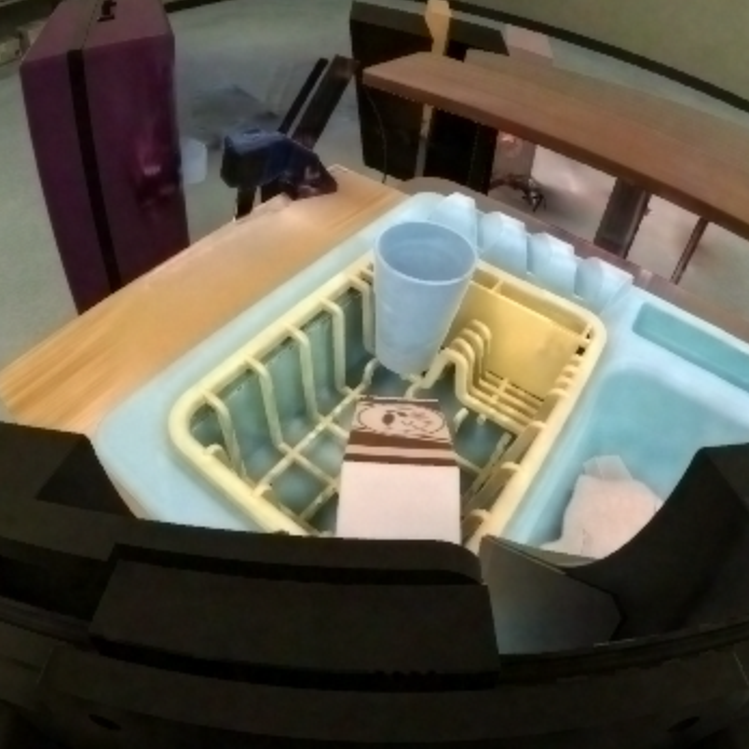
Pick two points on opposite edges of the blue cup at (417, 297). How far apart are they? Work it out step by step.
Actual size ≈ 4.0 cm
Edge pixels: (375, 297), (461, 297)
Size in the image = 461 - 375 = 86 px
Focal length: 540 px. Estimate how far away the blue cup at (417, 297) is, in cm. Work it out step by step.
Distance from the camera = focal length × actual size / size in the image = 540 × 4.0 / 86 = 25.1 cm
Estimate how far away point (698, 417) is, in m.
0.253
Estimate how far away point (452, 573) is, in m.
0.037
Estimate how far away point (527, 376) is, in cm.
28.2
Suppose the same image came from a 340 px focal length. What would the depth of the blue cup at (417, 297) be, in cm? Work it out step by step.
Distance from the camera = focal length × actual size / size in the image = 340 × 4.0 / 86 = 15.8 cm
